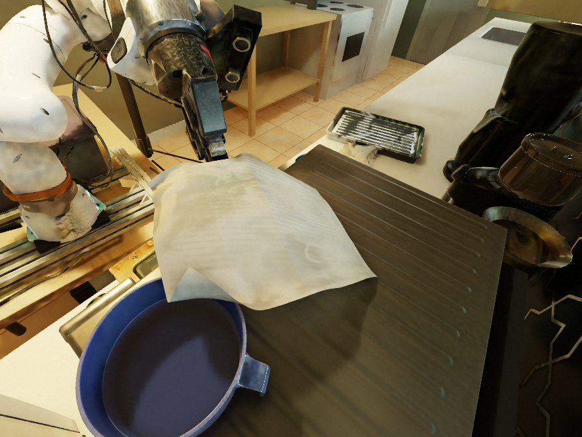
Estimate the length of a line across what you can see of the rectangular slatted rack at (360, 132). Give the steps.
Real span: about 28.6 cm
Edges: (338, 120), (416, 142)
Span in the image = sqrt((416 - 338)^2 + (142 - 120)^2) = 81 px
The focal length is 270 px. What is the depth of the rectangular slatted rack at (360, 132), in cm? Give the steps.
Depth = focal length * real span / span in the image = 270 * 28.6 / 81 = 95.3 cm
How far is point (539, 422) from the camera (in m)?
0.34
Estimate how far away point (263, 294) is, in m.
0.21
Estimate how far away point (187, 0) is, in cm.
32.0
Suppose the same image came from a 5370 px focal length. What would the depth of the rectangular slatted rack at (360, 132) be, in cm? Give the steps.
Depth = focal length * real span / span in the image = 5370 * 28.6 / 81 = 1896.1 cm
